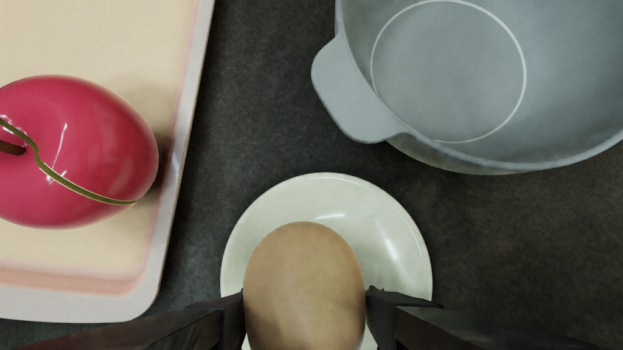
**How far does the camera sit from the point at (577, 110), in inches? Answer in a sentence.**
Looking through the camera, the point at (577, 110) is about 5 in away.

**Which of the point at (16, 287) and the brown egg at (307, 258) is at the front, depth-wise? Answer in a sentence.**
For the point at (16, 287) versus the brown egg at (307, 258), closer to the camera is the brown egg at (307, 258).

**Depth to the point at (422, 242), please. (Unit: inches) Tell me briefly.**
The depth at the point at (422, 242) is 6 in.

